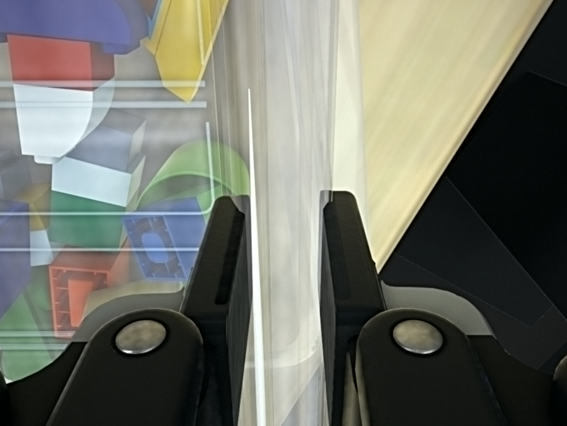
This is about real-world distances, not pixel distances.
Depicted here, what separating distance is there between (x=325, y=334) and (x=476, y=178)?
945mm

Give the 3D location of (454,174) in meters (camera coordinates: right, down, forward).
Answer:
(0.353, -0.079, 1.026)

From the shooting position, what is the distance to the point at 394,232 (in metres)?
0.313

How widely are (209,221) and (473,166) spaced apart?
978 millimetres

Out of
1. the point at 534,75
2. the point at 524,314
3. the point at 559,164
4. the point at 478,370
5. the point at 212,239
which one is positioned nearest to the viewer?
the point at 478,370

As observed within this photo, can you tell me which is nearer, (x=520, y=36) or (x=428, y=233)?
(x=520, y=36)

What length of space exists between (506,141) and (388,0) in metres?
0.753

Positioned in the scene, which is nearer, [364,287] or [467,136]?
[364,287]

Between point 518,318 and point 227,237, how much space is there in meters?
1.322

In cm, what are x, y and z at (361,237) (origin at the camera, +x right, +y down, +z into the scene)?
(1.2, 0.4, 7.4)

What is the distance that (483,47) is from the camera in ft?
0.869

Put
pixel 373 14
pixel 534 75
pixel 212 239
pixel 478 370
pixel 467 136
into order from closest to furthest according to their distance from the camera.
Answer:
pixel 478 370 < pixel 212 239 < pixel 373 14 < pixel 534 75 < pixel 467 136

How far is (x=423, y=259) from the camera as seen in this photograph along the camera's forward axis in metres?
1.154

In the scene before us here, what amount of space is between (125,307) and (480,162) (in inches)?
38.86

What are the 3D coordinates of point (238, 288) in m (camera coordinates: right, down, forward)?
(-0.006, 0.011, 0.073)

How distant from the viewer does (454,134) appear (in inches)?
11.25

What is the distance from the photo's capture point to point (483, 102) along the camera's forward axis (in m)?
0.278

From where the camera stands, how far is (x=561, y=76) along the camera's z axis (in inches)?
38.40

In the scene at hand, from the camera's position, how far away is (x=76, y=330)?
6.3cm

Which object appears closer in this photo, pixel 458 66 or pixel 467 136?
pixel 458 66

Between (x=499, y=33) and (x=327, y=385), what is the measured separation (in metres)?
0.249

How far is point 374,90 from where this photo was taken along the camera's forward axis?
27.4 cm

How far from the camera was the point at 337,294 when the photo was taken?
0.202 ft
